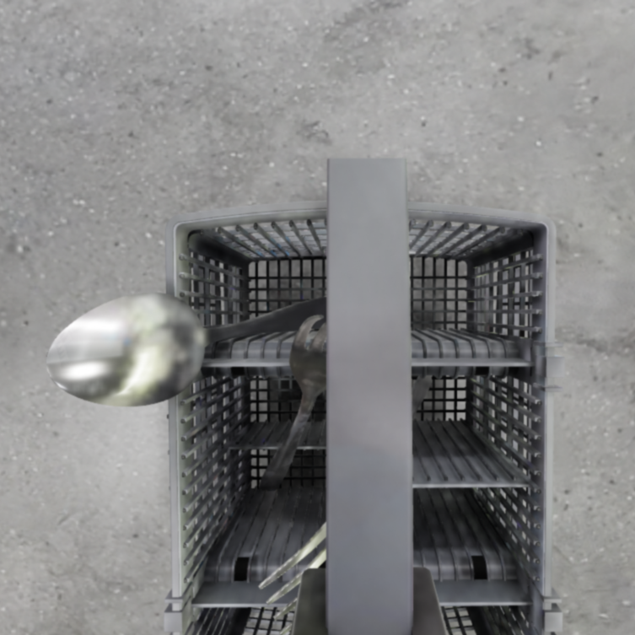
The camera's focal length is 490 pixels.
> What horizontal-and-vertical displacement aligns the gripper with the silver fork at pixel <305, 373>?
0.9 in to the left, then 1.7 in up
> How far must you still advance to be level with the silver spoon at pixel <110, 353>?
1.7 in
> how much do we shift the wrist sideways to center the fingers on the silver spoon at pixel <110, 353>
3.2 in to the left
> For the silver spoon at pixel <110, 353>, give the up-or-down offset from the gripper's boresight in the wrist image.
2.2 in up
> How far forward must the end effector still travel before its fingertips draw level with the silver fork at pixel <305, 373>?
3.3 in
